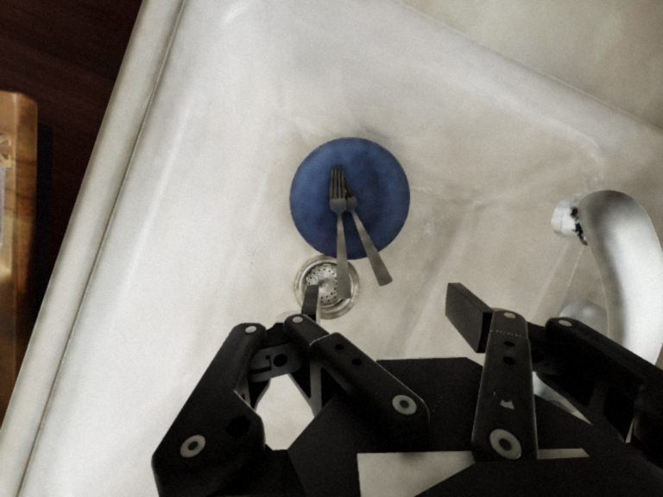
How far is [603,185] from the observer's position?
0.885ft

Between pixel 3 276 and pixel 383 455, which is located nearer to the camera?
pixel 383 455

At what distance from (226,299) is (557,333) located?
437mm

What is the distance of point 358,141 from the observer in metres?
0.367

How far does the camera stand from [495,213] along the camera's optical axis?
1.299 feet

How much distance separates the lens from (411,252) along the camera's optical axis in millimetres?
460

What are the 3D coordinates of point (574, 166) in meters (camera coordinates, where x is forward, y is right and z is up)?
(0.279, 0.253, 0.085)

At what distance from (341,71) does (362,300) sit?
340 mm

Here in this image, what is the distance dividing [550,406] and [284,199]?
1.344ft

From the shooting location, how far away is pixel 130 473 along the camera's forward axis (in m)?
0.318

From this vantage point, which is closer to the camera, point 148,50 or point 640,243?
point 640,243

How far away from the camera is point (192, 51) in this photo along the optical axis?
0.740ft

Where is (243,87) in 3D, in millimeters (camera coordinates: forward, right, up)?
(292, -96, 176)

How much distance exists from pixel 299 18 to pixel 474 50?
0.160 m

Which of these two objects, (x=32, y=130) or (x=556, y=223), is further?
(x=32, y=130)

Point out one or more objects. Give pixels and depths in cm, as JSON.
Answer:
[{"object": "small fork", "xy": [369, 247], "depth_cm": 39.1}, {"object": "large fork", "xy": [337, 204], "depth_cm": 42.3}, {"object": "blue bowl", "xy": [357, 157], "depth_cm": 41.1}]

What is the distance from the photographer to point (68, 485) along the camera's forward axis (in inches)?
10.46

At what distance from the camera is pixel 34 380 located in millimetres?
264
